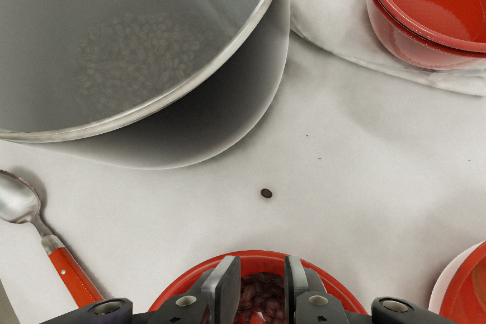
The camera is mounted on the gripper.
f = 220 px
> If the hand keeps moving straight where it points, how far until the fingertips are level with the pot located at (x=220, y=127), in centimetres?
4.2 cm.
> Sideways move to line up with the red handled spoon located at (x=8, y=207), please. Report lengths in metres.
Left 0.250 m.
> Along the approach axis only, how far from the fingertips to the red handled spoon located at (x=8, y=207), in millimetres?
103 mm.
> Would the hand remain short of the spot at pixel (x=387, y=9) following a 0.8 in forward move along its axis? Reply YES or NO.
YES.
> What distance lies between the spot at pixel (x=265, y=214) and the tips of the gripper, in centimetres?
9.4 cm.
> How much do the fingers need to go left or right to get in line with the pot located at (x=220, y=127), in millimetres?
Left 31 mm.
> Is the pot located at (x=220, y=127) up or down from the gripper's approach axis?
Up.
